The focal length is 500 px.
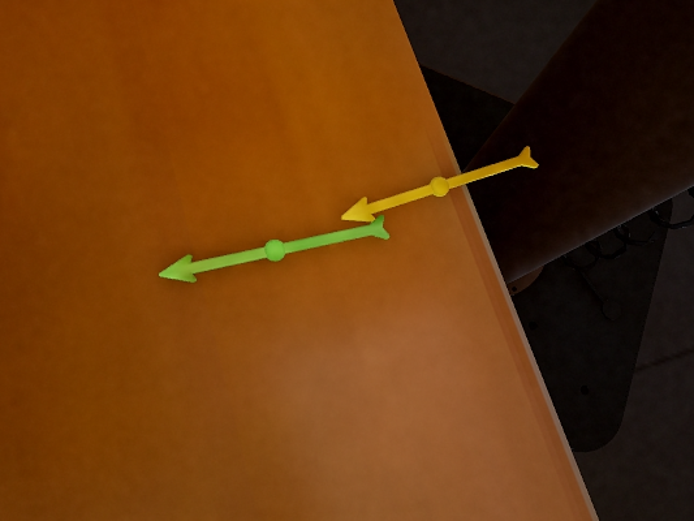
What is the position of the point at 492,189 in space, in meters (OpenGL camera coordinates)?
(0.148, 0.072, -0.512)

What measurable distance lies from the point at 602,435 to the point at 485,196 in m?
0.384

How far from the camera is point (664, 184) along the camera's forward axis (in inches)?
14.80

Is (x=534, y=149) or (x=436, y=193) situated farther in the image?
(x=534, y=149)

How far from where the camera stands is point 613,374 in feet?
2.289

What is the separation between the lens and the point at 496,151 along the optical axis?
1.623 feet

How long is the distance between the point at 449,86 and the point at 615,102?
1.602 feet

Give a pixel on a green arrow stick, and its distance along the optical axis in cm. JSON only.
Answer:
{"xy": [275, 248], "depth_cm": 21.1}

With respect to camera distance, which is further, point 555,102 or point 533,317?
point 533,317

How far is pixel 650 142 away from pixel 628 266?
46.6cm

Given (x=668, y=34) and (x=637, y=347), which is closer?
(x=668, y=34)

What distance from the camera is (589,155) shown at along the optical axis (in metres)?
0.381

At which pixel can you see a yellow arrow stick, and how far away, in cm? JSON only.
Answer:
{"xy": [436, 188], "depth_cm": 22.9}

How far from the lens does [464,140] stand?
2.529ft

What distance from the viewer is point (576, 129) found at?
0.377 metres

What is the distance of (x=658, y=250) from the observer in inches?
29.90

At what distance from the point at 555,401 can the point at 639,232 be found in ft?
0.969

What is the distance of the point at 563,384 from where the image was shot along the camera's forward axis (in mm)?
685

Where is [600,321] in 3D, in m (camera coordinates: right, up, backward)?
(0.359, -0.085, -0.717)
